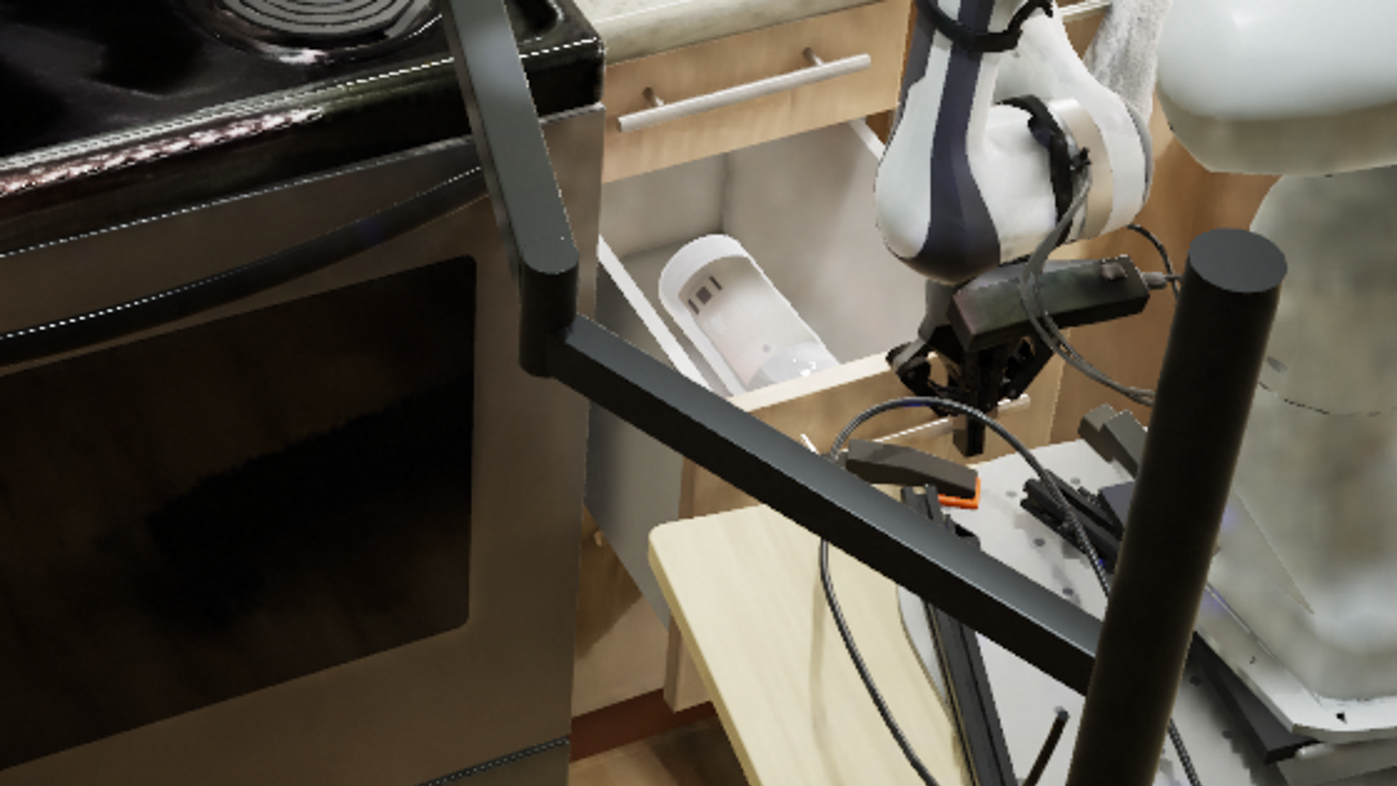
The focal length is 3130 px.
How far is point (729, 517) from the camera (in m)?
1.769
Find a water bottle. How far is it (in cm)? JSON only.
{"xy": [757, 338], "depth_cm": 248.4}
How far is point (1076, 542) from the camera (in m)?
1.751
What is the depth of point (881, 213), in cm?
194.4
